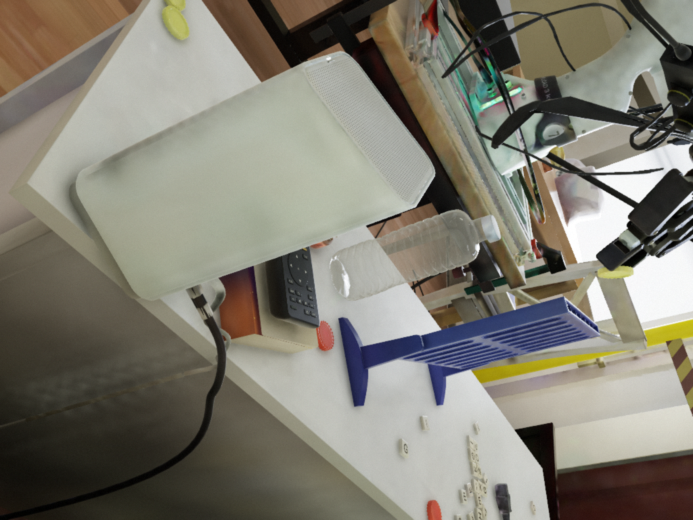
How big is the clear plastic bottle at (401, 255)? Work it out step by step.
True size ≈ 18.1 cm
Edge pixels: (332, 280), (482, 228)
Size in pixels = sqrt((482 - 332)^2 + (280 - 228)^2) = 159 px
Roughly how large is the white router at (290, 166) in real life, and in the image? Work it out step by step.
True size ≈ 22.1 cm
Edge pixels: (103, 256), (397, 116)
Size in pixels = sqrt((397 - 103)^2 + (256 - 116)^2) = 326 px
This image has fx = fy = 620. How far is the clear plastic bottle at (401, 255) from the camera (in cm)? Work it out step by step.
Distance = focal length * true size / size in pixels = 620 * 18.1 / 159 = 70.6 cm
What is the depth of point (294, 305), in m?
0.54
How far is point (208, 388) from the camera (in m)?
0.57
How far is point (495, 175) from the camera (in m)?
1.09
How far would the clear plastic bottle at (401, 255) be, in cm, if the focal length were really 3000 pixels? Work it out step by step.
Distance = focal length * true size / size in pixels = 3000 * 18.1 / 159 = 341.5 cm
